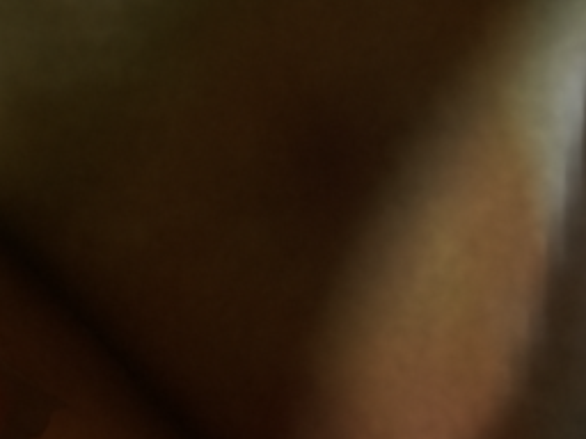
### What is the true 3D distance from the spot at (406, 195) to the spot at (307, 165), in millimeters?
21

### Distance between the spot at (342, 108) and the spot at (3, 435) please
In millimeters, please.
89

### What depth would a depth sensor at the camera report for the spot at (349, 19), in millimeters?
210

